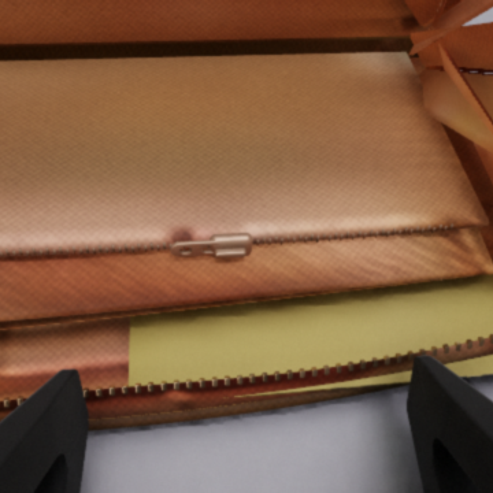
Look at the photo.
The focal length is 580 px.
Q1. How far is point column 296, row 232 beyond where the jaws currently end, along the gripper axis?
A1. around 0.025m

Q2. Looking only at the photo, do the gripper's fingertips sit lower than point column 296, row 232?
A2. yes

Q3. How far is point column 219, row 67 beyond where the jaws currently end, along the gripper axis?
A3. around 0.081m

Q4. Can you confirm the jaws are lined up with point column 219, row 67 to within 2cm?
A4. no

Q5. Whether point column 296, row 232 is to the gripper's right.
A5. yes

